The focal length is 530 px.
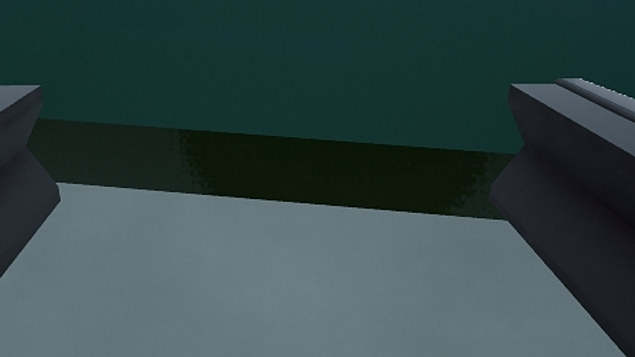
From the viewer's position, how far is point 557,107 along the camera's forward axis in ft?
0.260

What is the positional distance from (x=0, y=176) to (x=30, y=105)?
1.2 centimetres

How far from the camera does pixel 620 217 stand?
7.2 cm

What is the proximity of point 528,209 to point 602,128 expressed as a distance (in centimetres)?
2.0

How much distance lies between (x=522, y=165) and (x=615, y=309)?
33 mm

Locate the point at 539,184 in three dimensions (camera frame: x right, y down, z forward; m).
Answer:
(0.035, 0.001, 0.088)

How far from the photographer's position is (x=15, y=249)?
0.075 meters

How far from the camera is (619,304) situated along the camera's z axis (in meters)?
0.066

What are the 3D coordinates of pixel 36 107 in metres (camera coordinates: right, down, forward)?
(-0.046, -0.012, 0.082)

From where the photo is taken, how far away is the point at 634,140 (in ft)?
0.220

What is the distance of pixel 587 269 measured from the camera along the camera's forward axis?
0.238 feet

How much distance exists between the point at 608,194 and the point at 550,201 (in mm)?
13

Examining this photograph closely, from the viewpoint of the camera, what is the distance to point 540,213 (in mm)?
85

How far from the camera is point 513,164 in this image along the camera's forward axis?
96mm

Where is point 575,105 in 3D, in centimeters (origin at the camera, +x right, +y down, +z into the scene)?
(3.7, -1.1, 8.1)

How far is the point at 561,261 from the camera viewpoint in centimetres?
7.7

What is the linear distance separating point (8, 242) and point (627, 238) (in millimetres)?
83
